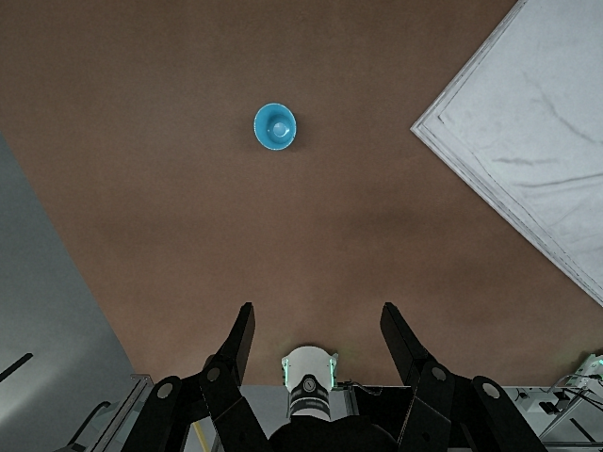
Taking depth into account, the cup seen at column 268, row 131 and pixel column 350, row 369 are 0.842 metres apart.
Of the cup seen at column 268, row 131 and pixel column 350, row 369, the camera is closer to the cup seen at column 268, row 131.
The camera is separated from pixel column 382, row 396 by 1.048 metres.
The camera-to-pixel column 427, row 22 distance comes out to 0.359 metres.
